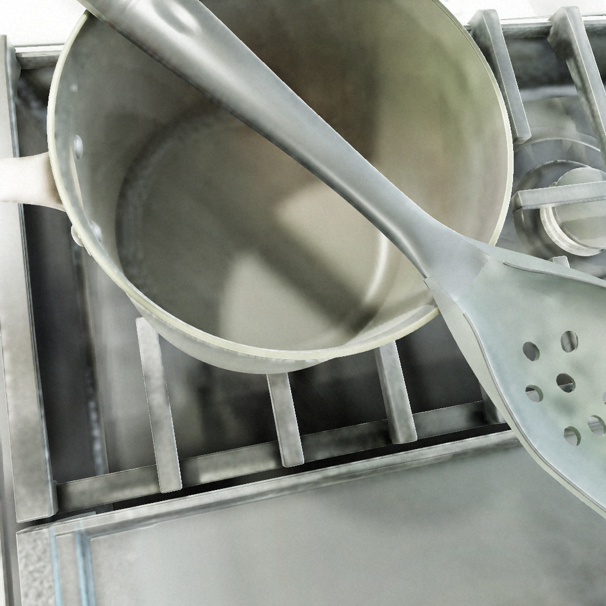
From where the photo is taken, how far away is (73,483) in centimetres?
29.8

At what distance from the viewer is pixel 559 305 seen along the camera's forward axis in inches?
8.26

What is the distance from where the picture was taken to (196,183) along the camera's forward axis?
1.060 feet

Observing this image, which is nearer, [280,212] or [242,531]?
[242,531]

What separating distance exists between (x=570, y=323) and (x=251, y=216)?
17.2 centimetres

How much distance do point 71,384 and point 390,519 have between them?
18.6 cm

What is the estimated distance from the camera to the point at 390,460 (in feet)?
1.014

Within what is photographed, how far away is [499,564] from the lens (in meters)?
0.312

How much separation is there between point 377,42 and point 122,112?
118mm

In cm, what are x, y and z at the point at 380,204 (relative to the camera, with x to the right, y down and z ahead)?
(2.5, -3.2, 19.9)

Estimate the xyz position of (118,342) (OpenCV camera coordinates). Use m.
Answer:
(-0.109, 0.023, 0.361)

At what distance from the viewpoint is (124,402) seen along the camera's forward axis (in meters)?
0.353

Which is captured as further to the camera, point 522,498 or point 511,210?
point 511,210

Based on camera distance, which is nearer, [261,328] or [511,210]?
[261,328]

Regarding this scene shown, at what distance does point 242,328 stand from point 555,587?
20.8cm

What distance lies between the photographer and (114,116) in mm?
267

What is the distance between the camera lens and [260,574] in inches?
11.48
